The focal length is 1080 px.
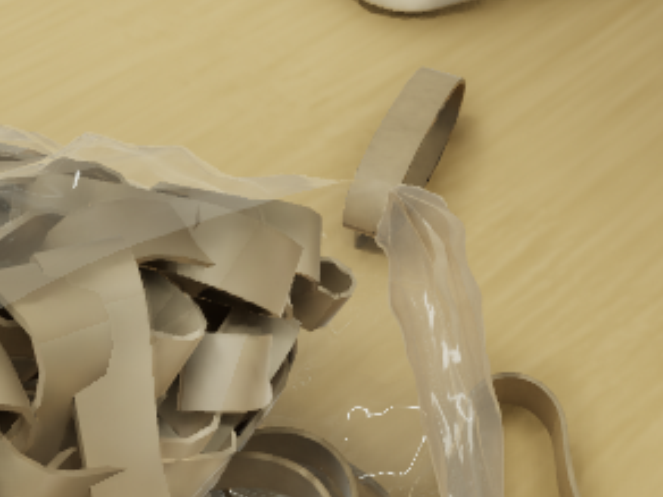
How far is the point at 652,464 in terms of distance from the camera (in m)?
0.24

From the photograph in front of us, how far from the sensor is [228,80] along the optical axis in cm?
32.6

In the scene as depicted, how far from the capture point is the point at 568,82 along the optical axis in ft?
1.06

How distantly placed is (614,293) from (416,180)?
6.2 centimetres

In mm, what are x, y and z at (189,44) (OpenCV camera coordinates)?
(-44, -63, 336)

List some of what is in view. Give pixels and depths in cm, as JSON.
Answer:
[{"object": "rubber band", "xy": [432, 114], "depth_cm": 28.2}]

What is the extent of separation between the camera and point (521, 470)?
0.795 ft

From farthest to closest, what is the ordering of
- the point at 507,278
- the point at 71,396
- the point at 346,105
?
the point at 346,105 → the point at 507,278 → the point at 71,396

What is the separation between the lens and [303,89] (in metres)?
0.32

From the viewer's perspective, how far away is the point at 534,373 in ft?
0.85

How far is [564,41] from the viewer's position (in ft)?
1.10

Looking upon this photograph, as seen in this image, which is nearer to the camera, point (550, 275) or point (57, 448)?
point (57, 448)

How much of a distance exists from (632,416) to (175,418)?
0.12m

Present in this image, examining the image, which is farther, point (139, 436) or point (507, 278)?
point (507, 278)

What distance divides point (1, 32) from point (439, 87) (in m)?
0.14

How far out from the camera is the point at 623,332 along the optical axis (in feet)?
0.87

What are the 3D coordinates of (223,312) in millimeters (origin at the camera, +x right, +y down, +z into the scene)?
(-20, 12, 203)

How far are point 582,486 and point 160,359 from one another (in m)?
0.12
